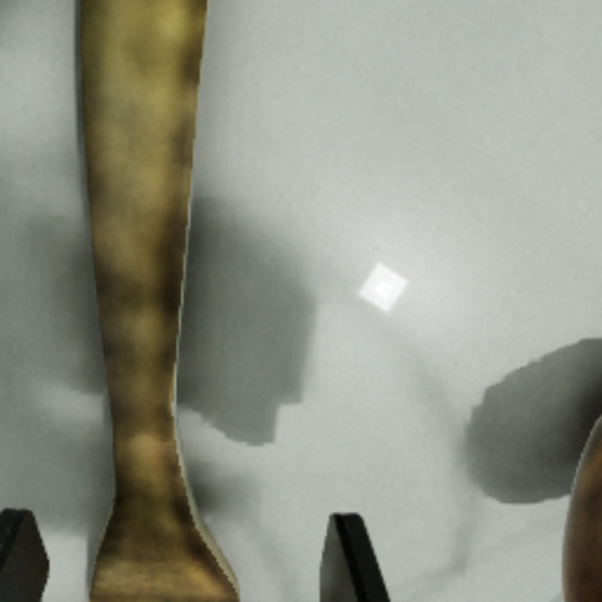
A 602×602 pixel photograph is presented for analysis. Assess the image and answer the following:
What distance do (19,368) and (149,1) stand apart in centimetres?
8.8

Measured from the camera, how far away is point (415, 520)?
0.450ft

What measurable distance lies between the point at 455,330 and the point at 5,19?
0.125m

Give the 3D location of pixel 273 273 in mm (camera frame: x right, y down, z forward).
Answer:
(-6, -6, 98)

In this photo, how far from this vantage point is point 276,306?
0.330ft

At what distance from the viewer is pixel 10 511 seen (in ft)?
0.220

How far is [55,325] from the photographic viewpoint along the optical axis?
9.3cm

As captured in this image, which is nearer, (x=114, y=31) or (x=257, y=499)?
(x=114, y=31)

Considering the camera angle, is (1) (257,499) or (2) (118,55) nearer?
(2) (118,55)

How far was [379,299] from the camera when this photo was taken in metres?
0.104

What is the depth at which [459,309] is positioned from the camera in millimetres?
109

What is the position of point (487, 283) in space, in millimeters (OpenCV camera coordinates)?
(47, -5, 108)

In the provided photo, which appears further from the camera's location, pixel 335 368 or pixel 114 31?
pixel 335 368

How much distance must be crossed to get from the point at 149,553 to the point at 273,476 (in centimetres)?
4.4

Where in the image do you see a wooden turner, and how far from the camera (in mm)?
[146,189], 76 mm

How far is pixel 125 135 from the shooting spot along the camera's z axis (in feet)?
0.235

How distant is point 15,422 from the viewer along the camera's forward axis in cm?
9.9

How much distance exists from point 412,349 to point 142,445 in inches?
2.74
